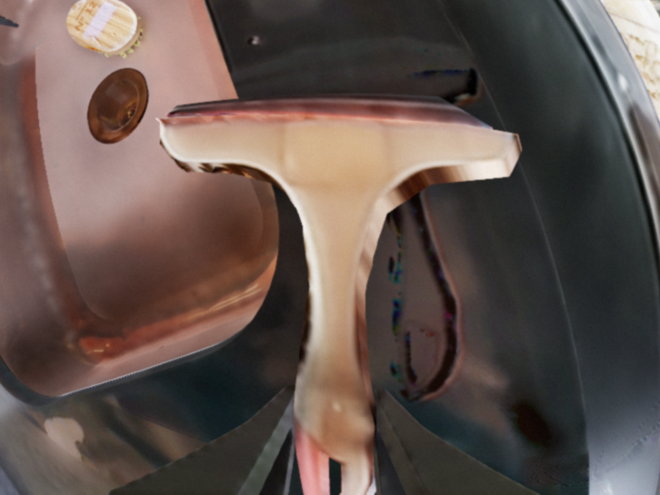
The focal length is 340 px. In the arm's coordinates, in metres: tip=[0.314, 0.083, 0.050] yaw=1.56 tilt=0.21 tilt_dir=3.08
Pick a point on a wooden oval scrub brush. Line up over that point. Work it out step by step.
Wooden oval scrub brush: at (115, 34)
Where the gripper would land: (335, 349)
Error right in the image ≈ -0.243 m
Error up in the image ≈ 0.250 m
Image right, in the arm's axes = (cos(yaw), sin(yaw)) = (cos(1.56), sin(1.56)) = (0.011, 1.000)
Image up, in the arm's axes = (-sin(yaw), cos(yaw)) = (-1.000, 0.011)
Move = error right × image right + error up × image up = -0.243 × (0.011, 1.000) + 0.250 × (-1.000, 0.011) = (-0.253, -0.240) m
Goal = tip + move = (0.314, 0.083) + (-0.253, -0.240) = (0.061, -0.157) m
Distance to move = √((-0.253)² + (-0.240)²) = 0.349 m
Lined up to begin with (within 0.02 m)? 0.349 ≥ 0.02, so no
